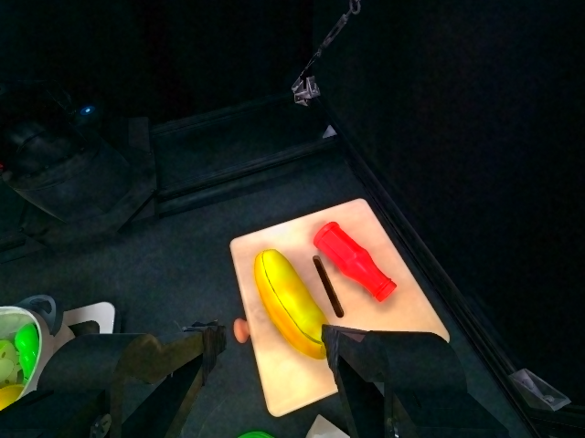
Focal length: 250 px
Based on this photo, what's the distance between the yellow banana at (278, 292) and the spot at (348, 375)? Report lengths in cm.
8.7cm
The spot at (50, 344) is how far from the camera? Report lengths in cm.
23.3cm
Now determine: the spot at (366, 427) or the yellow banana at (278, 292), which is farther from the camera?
The yellow banana at (278, 292)
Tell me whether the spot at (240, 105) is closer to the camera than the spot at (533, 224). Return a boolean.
False
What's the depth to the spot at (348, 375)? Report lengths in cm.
10.7cm
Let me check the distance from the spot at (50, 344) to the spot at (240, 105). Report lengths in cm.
47.6cm
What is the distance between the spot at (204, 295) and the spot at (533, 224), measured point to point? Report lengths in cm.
35.4cm
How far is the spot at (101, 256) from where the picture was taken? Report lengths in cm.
37.2cm
